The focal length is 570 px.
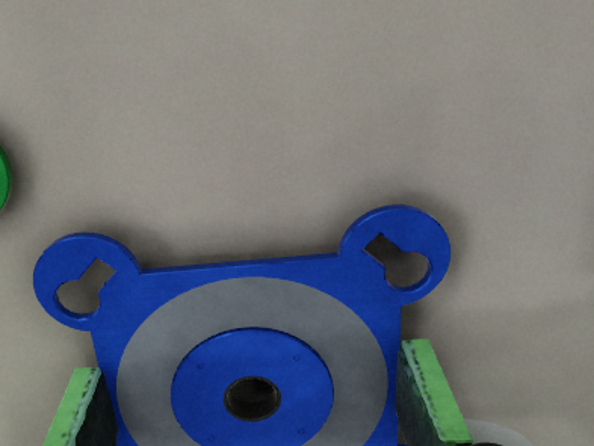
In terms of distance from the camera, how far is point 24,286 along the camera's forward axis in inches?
5.38

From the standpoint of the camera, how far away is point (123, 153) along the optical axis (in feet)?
0.412

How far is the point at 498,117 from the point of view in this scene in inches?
5.22

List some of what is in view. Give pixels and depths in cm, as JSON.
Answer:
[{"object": "blue plate", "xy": [348, 322], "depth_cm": 14.1}]

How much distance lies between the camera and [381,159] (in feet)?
0.438

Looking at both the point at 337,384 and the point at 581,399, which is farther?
the point at 581,399

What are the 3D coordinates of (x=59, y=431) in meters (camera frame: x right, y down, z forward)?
(-0.052, 0.046, 0.120)

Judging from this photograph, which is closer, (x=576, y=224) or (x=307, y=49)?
(x=307, y=49)

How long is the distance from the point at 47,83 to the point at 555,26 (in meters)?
0.109

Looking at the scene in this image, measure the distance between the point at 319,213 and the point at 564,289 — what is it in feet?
0.219

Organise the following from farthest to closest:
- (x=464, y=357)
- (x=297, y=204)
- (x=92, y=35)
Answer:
(x=464, y=357) → (x=297, y=204) → (x=92, y=35)

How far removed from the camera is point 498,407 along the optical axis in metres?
0.168

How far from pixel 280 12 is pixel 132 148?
0.145 ft

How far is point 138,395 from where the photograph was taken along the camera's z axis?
14.4cm

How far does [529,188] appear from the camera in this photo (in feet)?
0.462

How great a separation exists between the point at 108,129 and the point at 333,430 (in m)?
0.098

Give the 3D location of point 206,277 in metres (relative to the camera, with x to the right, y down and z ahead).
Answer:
(-0.021, 0.013, 0.132)

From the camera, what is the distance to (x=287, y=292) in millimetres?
136
